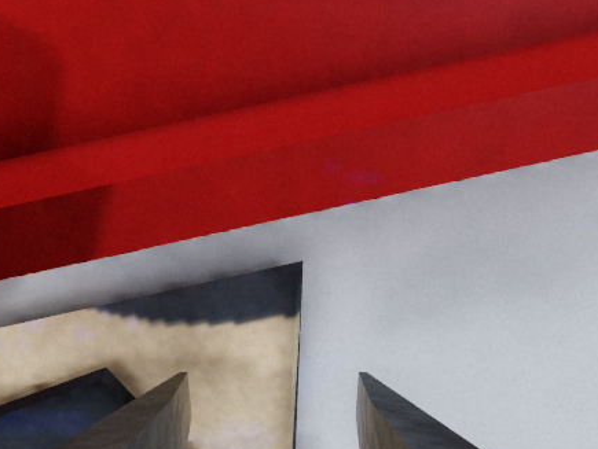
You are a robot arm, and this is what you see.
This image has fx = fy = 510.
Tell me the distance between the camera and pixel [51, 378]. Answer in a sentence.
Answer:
Pixel [51, 378] is at a depth of 9.7 centimeters.
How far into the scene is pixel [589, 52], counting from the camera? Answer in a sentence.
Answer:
From where the picture was taken, pixel [589, 52] is about 7.6 centimeters away.
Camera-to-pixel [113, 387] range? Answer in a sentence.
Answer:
The distance between the camera and pixel [113, 387] comes out to 9.4 centimeters.
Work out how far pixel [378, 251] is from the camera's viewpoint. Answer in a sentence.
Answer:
From where the picture was taken, pixel [378, 251] is about 10.7 centimeters away.
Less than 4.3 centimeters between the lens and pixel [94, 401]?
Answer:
Nope.
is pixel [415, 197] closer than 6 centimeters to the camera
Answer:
Nope.
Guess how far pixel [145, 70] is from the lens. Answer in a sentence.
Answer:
The z-distance from the camera to pixel [145, 70] is 8.7 centimeters.
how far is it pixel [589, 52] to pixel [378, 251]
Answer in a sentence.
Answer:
The straight-line distance between pixel [589, 52] and pixel [378, 251] is 4.8 centimeters.
